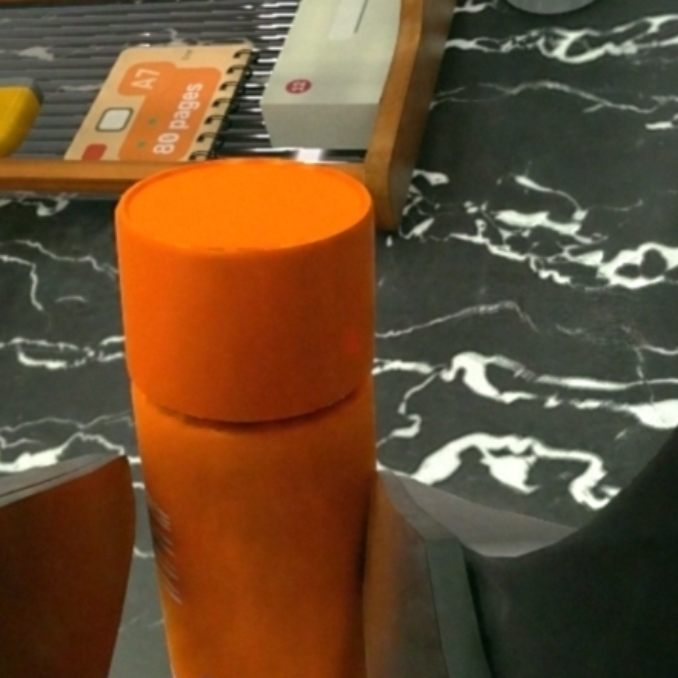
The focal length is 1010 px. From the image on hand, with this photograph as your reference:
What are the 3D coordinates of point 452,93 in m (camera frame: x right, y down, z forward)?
(0.060, -0.129, 0.531)

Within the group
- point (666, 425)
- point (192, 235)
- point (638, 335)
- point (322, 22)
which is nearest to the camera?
point (192, 235)

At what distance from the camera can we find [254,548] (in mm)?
118

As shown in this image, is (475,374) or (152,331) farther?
(475,374)

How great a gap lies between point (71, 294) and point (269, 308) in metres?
0.41

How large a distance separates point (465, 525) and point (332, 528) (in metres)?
0.04

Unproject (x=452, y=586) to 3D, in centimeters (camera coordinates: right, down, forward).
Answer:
(0.8, 1.7, 6.9)

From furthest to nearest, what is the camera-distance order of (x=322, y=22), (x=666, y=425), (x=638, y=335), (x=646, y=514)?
(x=322, y=22) → (x=638, y=335) → (x=666, y=425) → (x=646, y=514)

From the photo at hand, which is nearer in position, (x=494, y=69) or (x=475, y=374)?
(x=475, y=374)

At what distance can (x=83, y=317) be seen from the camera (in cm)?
47.8

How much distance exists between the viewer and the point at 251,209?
111 millimetres

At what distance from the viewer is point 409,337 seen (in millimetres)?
435

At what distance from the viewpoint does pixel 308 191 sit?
11.6 centimetres

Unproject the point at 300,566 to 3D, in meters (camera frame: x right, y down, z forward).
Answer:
(-0.005, 0.027, 0.120)

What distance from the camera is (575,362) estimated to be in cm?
41.2

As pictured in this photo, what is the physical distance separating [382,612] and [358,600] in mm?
25

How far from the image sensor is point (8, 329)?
0.48 meters

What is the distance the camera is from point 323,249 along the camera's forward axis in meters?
0.10

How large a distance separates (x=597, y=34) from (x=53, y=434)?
34.7cm

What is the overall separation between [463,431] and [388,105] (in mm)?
162

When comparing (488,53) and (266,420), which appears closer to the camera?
(266,420)

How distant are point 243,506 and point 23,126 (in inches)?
19.04

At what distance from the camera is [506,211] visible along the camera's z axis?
471 millimetres
